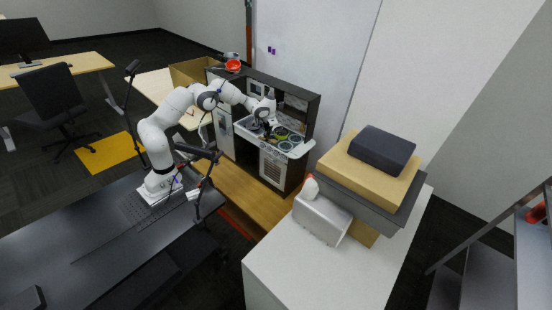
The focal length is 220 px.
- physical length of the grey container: 22.1 cm
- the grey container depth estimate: 78.8 cm
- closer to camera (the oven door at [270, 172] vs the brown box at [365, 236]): The brown box
